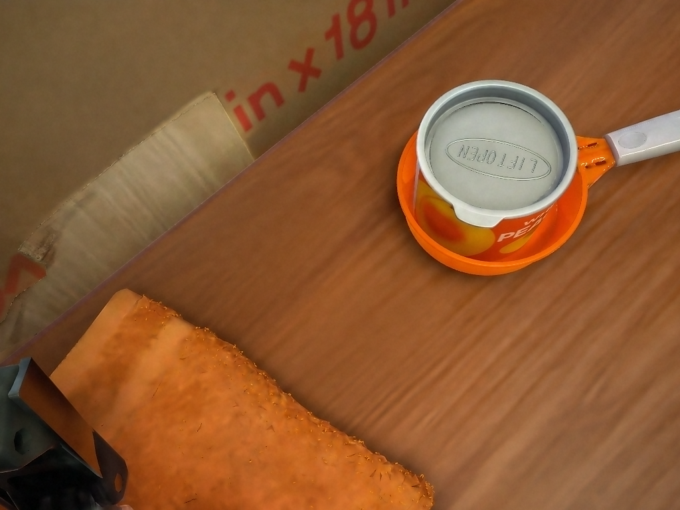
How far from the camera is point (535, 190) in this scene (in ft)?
0.71

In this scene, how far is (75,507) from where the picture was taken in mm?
148

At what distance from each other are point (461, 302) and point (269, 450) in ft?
0.38

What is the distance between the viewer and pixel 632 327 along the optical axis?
0.25m

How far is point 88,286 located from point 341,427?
177mm

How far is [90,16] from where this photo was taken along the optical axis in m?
0.22

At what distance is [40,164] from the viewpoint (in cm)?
24.8

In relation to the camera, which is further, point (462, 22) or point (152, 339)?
point (462, 22)

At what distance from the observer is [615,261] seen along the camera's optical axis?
26.0cm

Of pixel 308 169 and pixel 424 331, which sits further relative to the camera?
pixel 308 169

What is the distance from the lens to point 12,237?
0.856 ft

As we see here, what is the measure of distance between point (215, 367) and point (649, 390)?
0.20 m

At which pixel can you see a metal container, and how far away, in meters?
(476, 145), 0.226 meters

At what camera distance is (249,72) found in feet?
0.96

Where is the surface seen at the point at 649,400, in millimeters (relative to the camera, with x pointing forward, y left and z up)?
(236, -141, -66)

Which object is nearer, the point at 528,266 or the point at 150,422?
the point at 150,422

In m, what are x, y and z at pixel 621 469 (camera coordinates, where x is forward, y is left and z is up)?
(0.227, -0.124, -0.094)

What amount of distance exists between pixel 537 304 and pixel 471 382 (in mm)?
51
